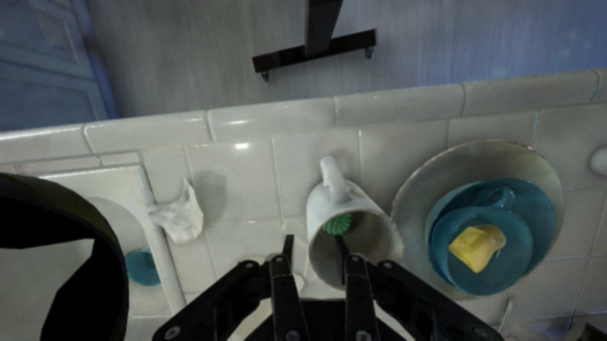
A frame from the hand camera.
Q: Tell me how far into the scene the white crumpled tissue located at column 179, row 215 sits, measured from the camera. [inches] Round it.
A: 10 in
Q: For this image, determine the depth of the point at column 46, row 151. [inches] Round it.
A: 10 in
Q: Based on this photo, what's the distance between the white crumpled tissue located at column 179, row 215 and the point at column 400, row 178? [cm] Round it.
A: 29 cm
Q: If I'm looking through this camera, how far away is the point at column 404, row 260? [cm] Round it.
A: 26 cm
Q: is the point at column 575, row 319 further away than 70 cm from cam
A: No
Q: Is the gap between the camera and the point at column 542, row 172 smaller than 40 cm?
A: Yes
